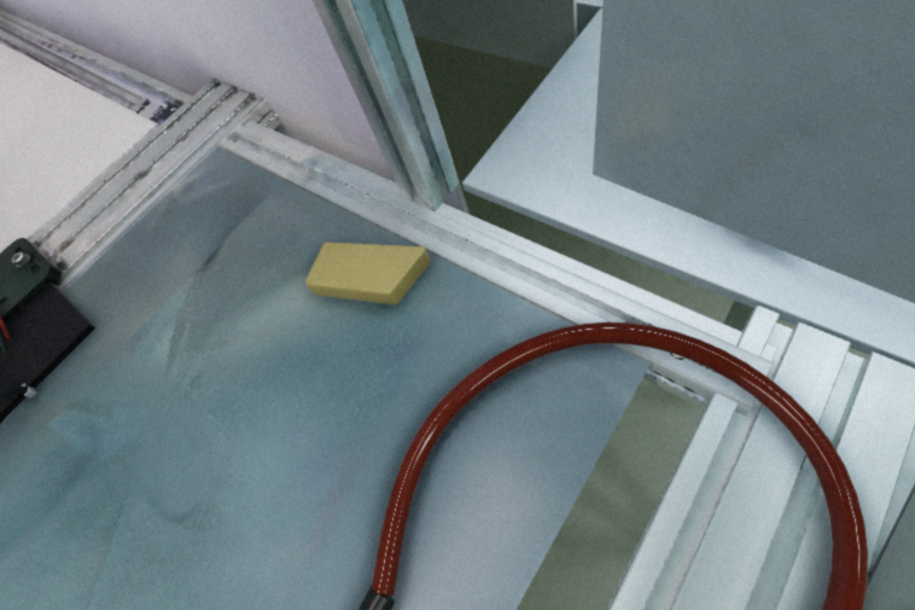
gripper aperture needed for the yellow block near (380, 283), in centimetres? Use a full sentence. A grasp on the yellow block near (380, 283) requires a jaw opening of about 3.6 centimeters.
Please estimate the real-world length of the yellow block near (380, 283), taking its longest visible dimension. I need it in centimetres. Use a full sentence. The length of the yellow block near (380, 283) is about 7.0 centimeters.
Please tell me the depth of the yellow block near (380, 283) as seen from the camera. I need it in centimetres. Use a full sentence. The camera's distance to the yellow block near (380, 283) comes out to 30.8 centimeters.
